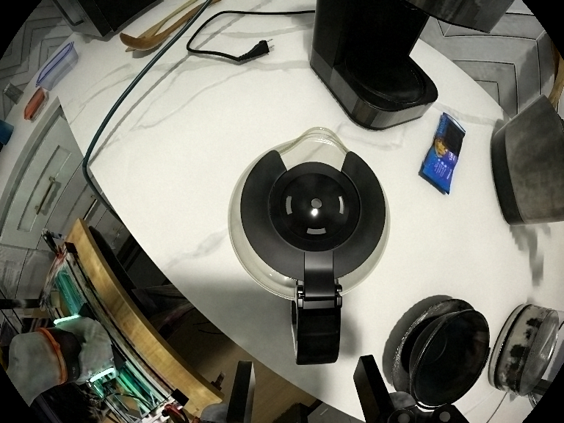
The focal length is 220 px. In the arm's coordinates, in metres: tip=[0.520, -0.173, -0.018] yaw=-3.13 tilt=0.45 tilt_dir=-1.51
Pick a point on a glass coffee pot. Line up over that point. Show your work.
Glass coffee pot: at (323, 241)
Spot straight below the gripper: (303, 356)
Gap right in the image ≈ 0.012 m
Gap up in the image ≈ 0.071 m
Image right, in the arm's axes = (cos(yaw), sin(yaw)) = (cos(-3.13), sin(-3.13)) = (-1.000, -0.012)
Image up, in the arm's axes = (-sin(yaw), cos(yaw)) = (0.012, -1.000)
Move = gap right * image right + gap up * image up = 0.012 * (-1.000, -0.012) + 0.071 * (0.012, -1.000) = (-0.011, -0.071) m
Goal = tip + move = (0.520, -0.173) + (-0.011, -0.071) = (0.509, -0.244) m
Distance to move = sqrt((-0.011)^2 + (-0.071)^2) = 0.072 m
Lined up to begin with (within 0.02 m)? 0.072 >= 0.02, so no
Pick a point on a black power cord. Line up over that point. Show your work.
Black power cord: at (259, 47)
Spot straight below the gripper: (303, 356)
Gap right in the image ≈ -0.049 m
Gap up in the image ≈ 0.363 m
Image right, in the arm's axes = (cos(yaw), sin(yaw)) = (cos(-3.13), sin(-3.13)) = (-1.000, -0.012)
Image up, in the arm's axes = (-sin(yaw), cos(yaw)) = (0.012, -1.000)
Move = gap right * image right + gap up * image up = -0.049 * (-1.000, -0.012) + 0.363 * (0.012, -1.000) = (0.053, -0.362) m
Goal = tip + move = (0.520, -0.173) + (0.053, -0.362) = (0.573, -0.535) m
Distance to move = sqrt(0.053^2 + (-0.362)^2) = 0.366 m
Lined up to begin with (within 0.02 m)? 0.366 >= 0.02, so no
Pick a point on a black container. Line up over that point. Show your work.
Black container: at (457, 356)
Spot straight below the gripper: (303, 356)
Gap right in the image ≈ 0.200 m
Gap up in the image ≈ -0.076 m
Image right, in the arm's axes = (cos(yaw), sin(yaw)) = (cos(-3.13), sin(-3.13)) = (-1.000, -0.012)
Image up, in the arm's axes = (-sin(yaw), cos(yaw)) = (0.012, -1.000)
Move = gap right * image right + gap up * image up = 0.200 * (-1.000, -0.012) + (-0.076) * (0.012, -1.000) = (-0.201, 0.074) m
Goal = tip + move = (0.520, -0.173) + (-0.201, 0.074) = (0.319, -0.099) m
Distance to move = sqrt((-0.201)^2 + 0.074^2) = 0.214 m
Lined up to begin with (within 0.02 m)? 0.214 >= 0.02, so no
